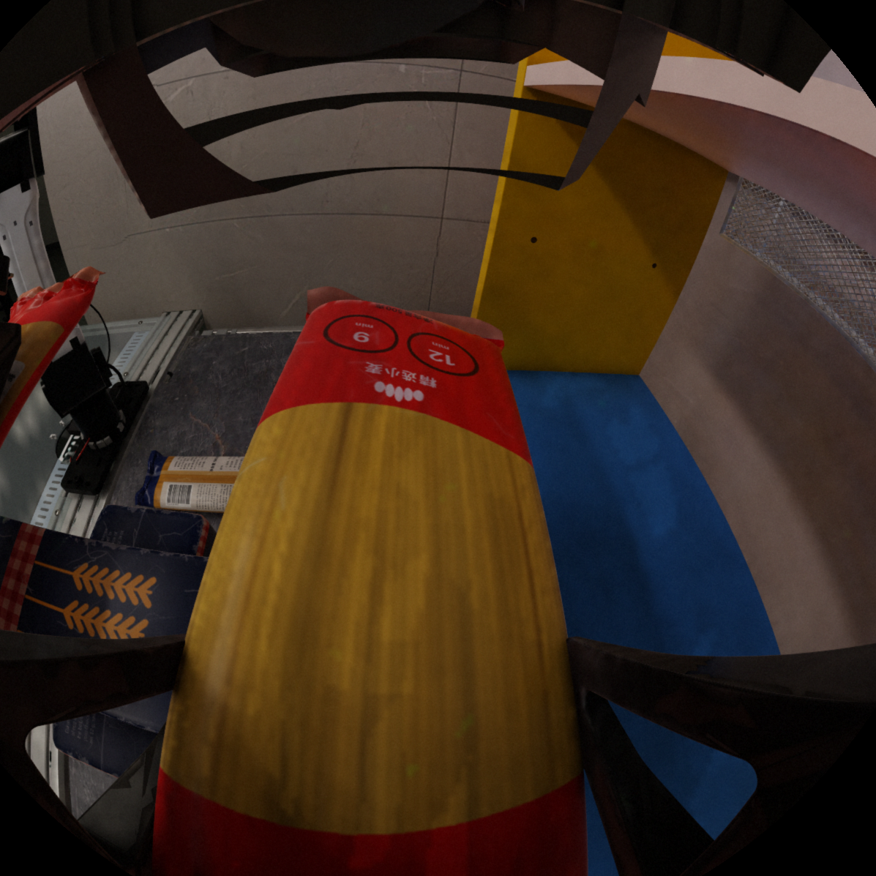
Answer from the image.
How far is it, along the gripper's heading, from the fingertips to the wire mesh basket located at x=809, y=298? -> That'd be 8.7 cm.
Looking at the image, does the wire mesh basket sit to the right of the end effector? -> yes
